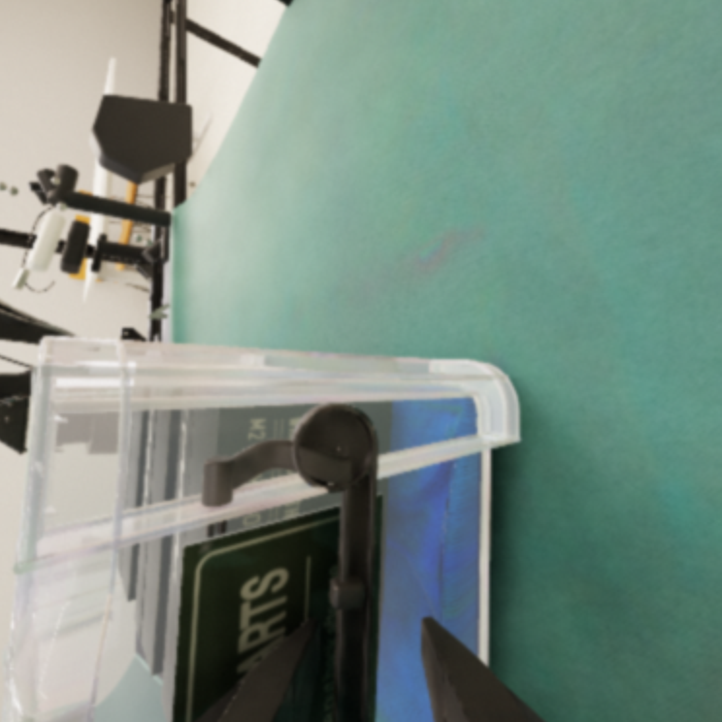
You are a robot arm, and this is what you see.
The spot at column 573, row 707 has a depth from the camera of 16.1 centimeters.
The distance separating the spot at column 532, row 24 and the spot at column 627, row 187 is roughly 10.0 centimeters.
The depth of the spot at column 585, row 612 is 15.7 centimeters.
